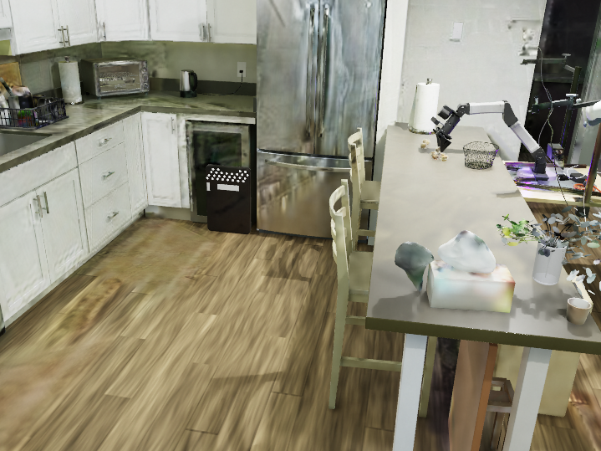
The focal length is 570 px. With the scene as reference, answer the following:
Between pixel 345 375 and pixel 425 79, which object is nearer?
pixel 345 375

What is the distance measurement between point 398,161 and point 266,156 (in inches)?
50.19

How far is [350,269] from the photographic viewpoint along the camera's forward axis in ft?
8.209

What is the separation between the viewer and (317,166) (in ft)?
12.935

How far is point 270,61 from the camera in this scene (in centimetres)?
380.1

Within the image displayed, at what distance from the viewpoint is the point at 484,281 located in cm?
160.9

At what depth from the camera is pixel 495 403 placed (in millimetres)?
2132

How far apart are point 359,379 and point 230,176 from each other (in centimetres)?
197.1

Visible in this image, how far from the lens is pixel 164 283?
11.885 feet

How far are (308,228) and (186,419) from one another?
196.6 centimetres

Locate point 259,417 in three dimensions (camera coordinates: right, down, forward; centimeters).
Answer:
(-18.3, 85.2, 252.6)

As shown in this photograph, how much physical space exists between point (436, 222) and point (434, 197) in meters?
0.311

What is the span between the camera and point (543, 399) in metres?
2.550

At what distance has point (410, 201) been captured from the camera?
2486 millimetres

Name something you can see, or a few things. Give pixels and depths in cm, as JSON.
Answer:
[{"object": "white paper towel roll", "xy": [427, 92], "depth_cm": 354.5}, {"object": "wooden chair", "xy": [351, 279], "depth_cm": 241.7}]

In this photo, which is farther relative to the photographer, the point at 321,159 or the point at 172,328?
the point at 321,159

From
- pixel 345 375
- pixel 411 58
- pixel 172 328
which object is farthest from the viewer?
pixel 411 58

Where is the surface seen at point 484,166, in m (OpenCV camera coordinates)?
(0.953, -0.303, 2.936)
